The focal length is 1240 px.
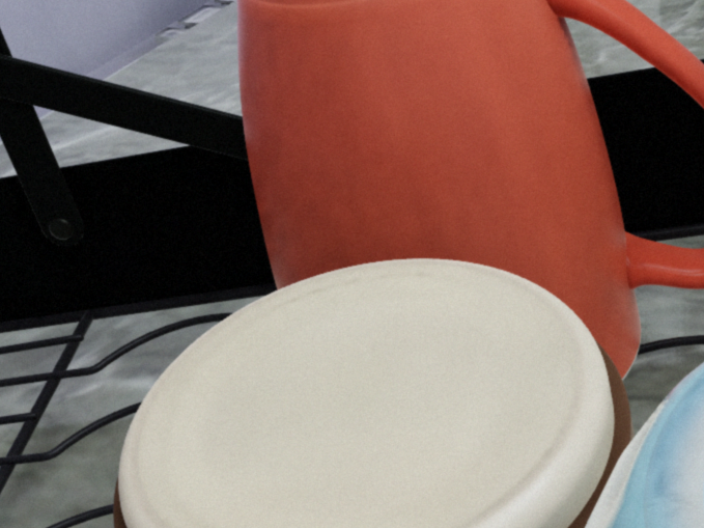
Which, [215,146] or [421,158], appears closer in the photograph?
[421,158]

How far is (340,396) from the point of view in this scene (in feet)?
0.52

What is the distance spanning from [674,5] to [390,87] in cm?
32.4

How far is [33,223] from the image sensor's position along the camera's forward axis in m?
0.36

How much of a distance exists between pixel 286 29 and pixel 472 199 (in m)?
0.05

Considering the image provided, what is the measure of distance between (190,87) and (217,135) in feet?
0.83

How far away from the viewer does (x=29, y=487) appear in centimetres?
34.7

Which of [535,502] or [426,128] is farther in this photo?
[426,128]

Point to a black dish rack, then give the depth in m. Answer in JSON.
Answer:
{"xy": [94, 250], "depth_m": 0.362}

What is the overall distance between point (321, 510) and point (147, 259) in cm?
22.7

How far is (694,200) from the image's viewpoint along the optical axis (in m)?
0.32

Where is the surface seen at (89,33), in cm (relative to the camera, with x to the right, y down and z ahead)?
(-14.6, -12.9, 70.5)

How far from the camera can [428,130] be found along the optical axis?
0.23 metres

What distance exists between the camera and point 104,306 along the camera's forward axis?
0.37 metres

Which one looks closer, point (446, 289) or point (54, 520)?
point (446, 289)

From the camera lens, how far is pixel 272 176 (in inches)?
9.95

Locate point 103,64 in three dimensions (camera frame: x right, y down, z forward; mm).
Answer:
(-140, -112, 709)

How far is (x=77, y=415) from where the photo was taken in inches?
14.61
